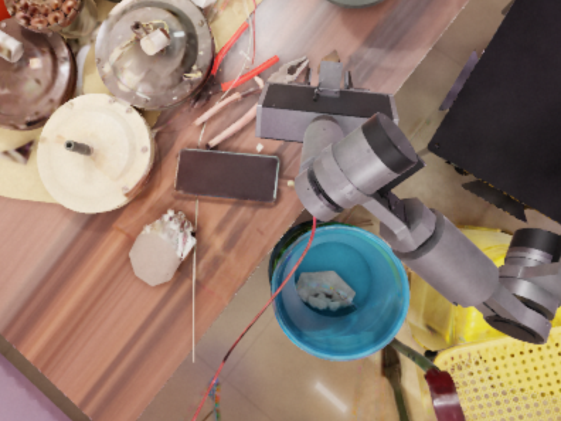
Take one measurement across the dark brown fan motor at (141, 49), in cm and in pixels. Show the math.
True size ≈ 19.3 cm
Endpoints: (94, 49), (215, 49)
Size in the image = 215 − 94 = 121 px
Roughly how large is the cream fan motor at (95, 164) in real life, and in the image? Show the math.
True size ≈ 18.7 cm
Endpoints: (95, 93), (95, 212)
Size in the image = 212 − 93 = 119 px
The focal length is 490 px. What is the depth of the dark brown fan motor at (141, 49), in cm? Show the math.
Distance = focal length × true size ÷ size in the image = 490 × 19.3 ÷ 121 = 78.2 cm
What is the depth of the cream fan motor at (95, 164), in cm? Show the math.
Distance = focal length × true size ÷ size in the image = 490 × 18.7 ÷ 119 = 77.0 cm
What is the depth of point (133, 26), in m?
0.680
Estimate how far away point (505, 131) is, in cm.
115.5
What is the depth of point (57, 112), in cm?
78.1
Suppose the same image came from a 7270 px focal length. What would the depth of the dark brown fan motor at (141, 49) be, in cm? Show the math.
Distance = focal length × true size ÷ size in the image = 7270 × 19.3 ÷ 121 = 1159.6 cm
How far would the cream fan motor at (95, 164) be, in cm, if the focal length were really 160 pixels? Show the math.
Distance = focal length × true size ÷ size in the image = 160 × 18.7 ÷ 119 = 25.1 cm
